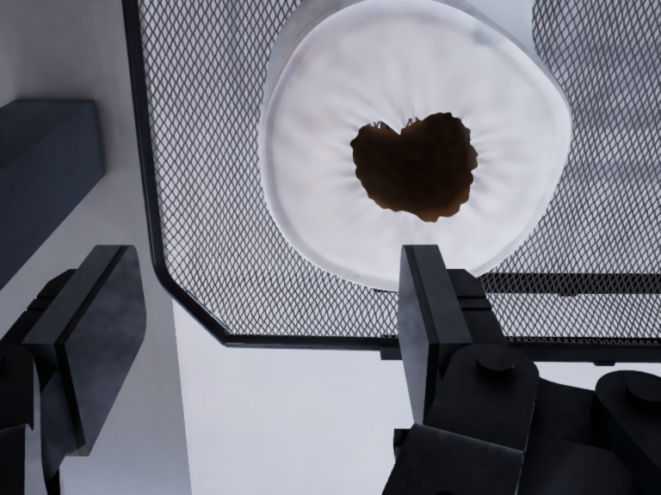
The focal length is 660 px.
Please estimate how far the file tray rack at (555, 355) lies from the black mesh file tray at (159, 262). (Unit: cm) -> 19.9 centimeters
Tell me which of the point at (353, 375) and the black mesh file tray at (159, 262) sits nearer to the lens. -> the black mesh file tray at (159, 262)
The point at (435, 437) to the point at (604, 409), how far? (Unit: cm) -> 2.6 centimeters
